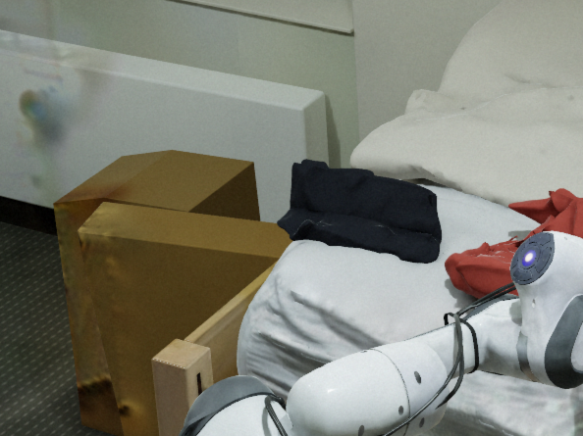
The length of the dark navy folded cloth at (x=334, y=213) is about 24 centimeters.
